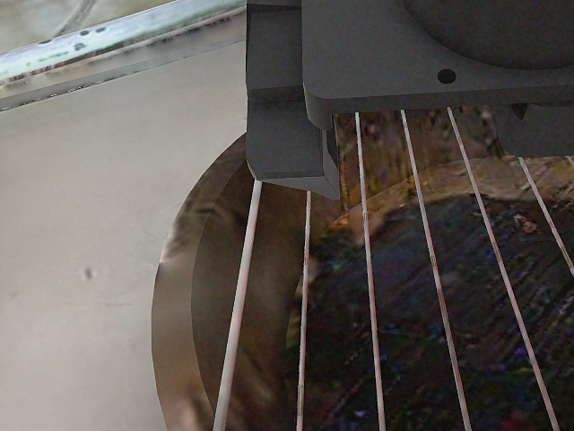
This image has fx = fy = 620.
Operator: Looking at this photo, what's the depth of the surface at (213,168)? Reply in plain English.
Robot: I'd say 30.7 cm.
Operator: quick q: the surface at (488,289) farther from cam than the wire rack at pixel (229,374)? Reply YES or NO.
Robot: YES.
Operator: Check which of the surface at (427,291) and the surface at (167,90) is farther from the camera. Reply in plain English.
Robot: The surface at (167,90) is further.
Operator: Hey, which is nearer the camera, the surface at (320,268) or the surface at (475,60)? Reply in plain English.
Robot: the surface at (475,60)
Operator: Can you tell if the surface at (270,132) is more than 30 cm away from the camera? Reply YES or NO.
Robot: NO.
